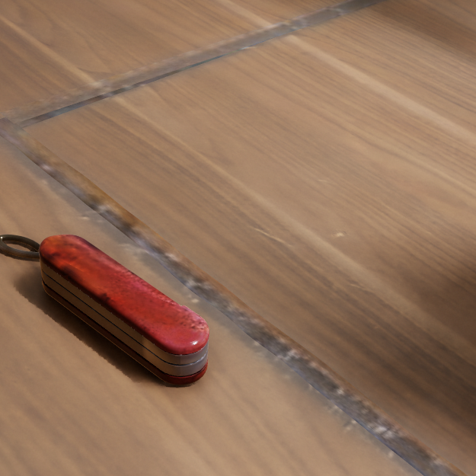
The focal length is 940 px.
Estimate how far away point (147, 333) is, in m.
0.451
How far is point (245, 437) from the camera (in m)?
0.442
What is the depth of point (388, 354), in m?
0.489
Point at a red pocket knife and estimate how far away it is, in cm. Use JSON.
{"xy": [106, 299], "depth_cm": 46.6}
